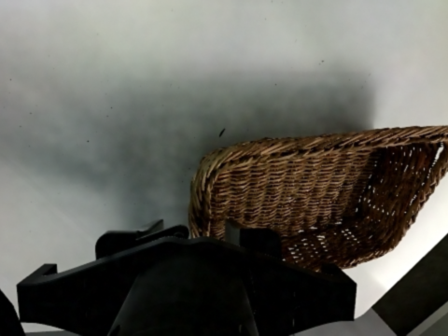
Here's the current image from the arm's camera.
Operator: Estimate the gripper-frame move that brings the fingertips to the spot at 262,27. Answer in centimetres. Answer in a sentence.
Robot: Measured from the fingertips in gripper coordinates, the spot at 262,27 lies 6.0 centimetres to the right, 18.1 centimetres up and 0.9 centimetres forward.
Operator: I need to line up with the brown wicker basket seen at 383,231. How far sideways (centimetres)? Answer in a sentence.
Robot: Relative to the jaws, the side-to-side position of the brown wicker basket seen at 383,231 is 26.5 centimetres to the right.
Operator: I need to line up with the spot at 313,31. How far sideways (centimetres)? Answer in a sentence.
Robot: Relative to the jaws, the side-to-side position of the spot at 313,31 is 11.1 centimetres to the right.
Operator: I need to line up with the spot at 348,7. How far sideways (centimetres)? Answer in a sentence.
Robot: Relative to the jaws, the side-to-side position of the spot at 348,7 is 14.3 centimetres to the right.
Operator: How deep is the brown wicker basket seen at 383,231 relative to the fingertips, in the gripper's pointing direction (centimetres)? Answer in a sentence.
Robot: The along-axis distance from the fingertips to the brown wicker basket seen at 383,231 works out to 10.2 centimetres.
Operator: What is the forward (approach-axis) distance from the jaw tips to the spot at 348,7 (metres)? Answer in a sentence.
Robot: The approach depth from the fingertips to the spot at 348,7 is about 0.023 metres.
